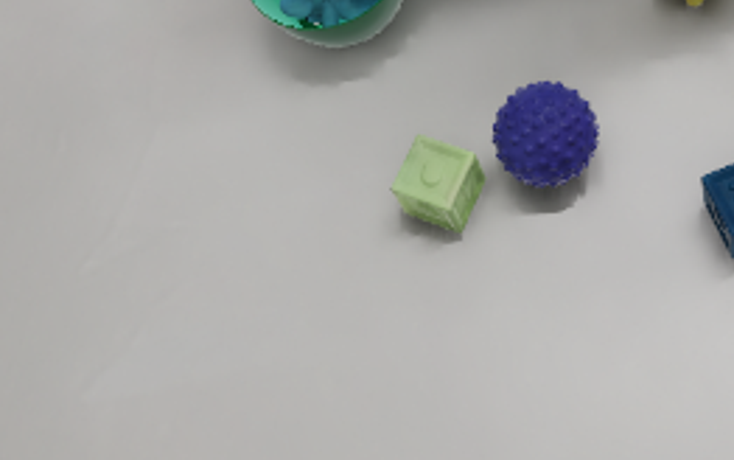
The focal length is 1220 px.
<question>What distance is the purple ball located at (530, 124) from the camera at?
a. 52.2 in
b. 37.2 in
c. 102.6 in
d. 73.2 in</question>
<answer>b</answer>
<question>How far does the spot at pixel (18, 192) lie from the point of view of this shot?
a. 22.7 in
b. 45.3 in
c. 90.2 in</question>
<answer>b</answer>
<question>At what distance from the camera does the spot at pixel (71, 290) appear?
a. 81.9 in
b. 155.5 in
c. 22.8 in
d. 43.2 in</question>
<answer>d</answer>
